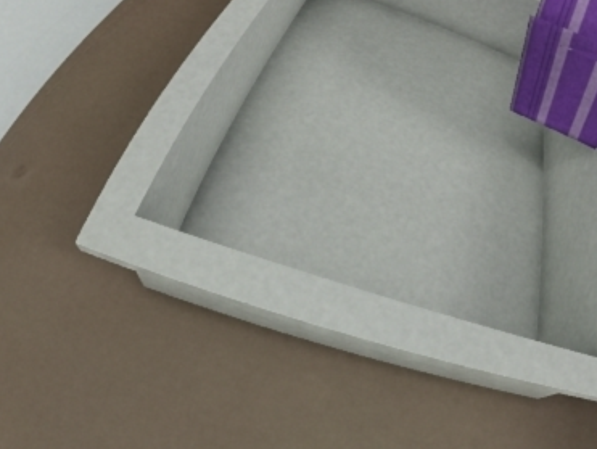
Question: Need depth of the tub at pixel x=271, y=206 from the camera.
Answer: Its depth is about 30.7 cm.

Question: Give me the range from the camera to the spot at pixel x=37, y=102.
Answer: Maybe 33.1 cm.

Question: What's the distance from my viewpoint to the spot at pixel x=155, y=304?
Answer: Around 27.3 cm.

